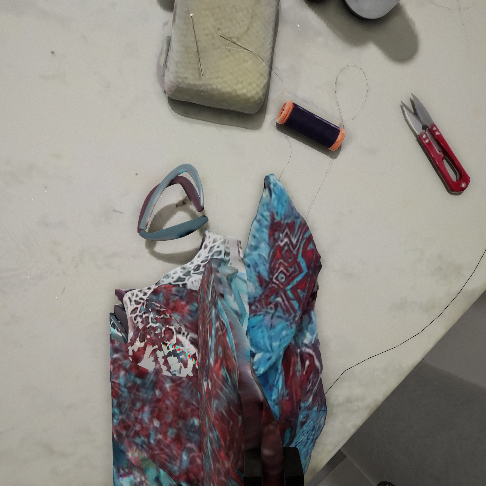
To land the fingertips on the red thread snips at pixel (434, 145), translate the gripper 16.6 centimeters to the right, 15.4 centimeters up and 23.2 centimeters forward.
Depth-wise, along the approach, the navy thread spool at pixel (303, 121) lies in front of the fingers by 18.2 centimeters.
In the plane perpendicular to the gripper's axis, the tool must move to align with the navy thread spool at pixel (303, 121) by 3.4 centimeters to the right and 17.0 centimeters up.
